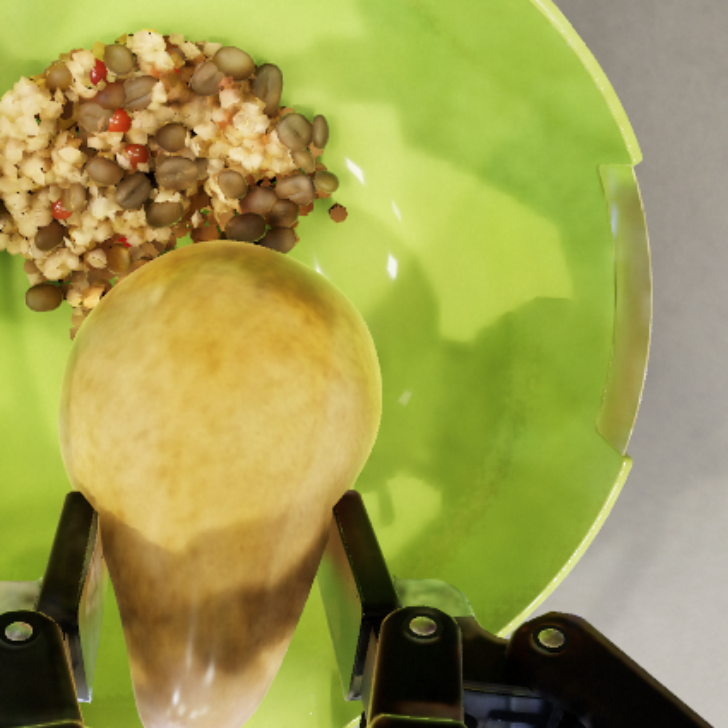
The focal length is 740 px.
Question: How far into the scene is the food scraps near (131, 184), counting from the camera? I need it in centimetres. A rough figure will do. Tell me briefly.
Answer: The z-distance from the camera to the food scraps near (131, 184) is 17 cm.

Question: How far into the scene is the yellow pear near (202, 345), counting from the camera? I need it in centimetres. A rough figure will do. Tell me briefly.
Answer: The z-distance from the camera to the yellow pear near (202, 345) is 13 cm.

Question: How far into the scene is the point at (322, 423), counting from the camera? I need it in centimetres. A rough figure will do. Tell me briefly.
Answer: The z-distance from the camera to the point at (322, 423) is 13 cm.

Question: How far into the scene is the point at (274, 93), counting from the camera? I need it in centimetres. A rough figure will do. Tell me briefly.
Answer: The z-distance from the camera to the point at (274, 93) is 18 cm.

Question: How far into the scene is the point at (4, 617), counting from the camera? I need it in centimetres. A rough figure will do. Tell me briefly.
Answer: The z-distance from the camera to the point at (4, 617) is 9 cm.

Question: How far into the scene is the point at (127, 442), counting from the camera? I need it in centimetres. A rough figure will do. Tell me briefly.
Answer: The z-distance from the camera to the point at (127, 442) is 12 cm.

